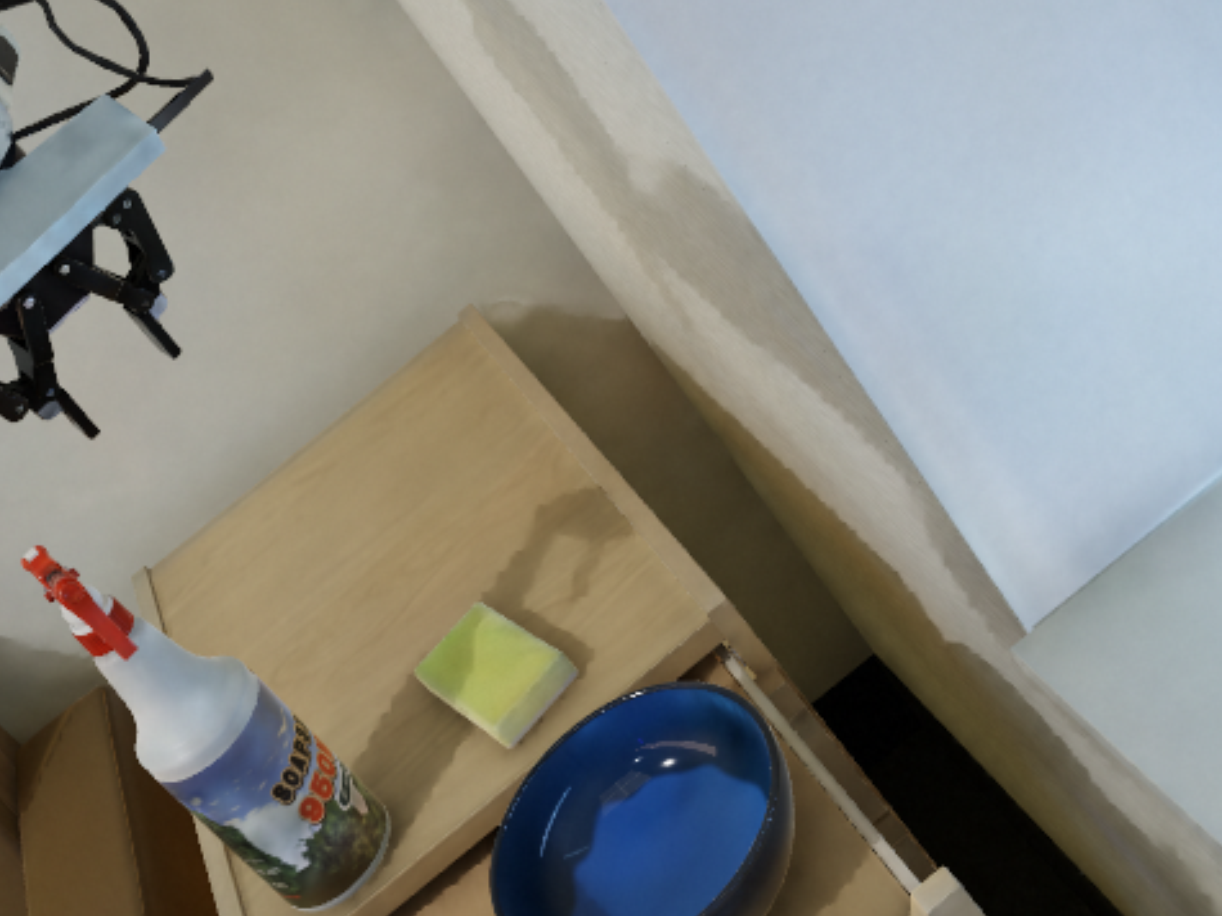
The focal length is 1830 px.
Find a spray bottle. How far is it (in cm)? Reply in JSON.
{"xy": [317, 824], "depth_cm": 112.6}
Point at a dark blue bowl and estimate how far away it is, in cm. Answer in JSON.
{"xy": [626, 796], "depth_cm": 110.0}
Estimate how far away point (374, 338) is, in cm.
165.1
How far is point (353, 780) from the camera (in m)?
1.164
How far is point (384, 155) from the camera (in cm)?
159.8
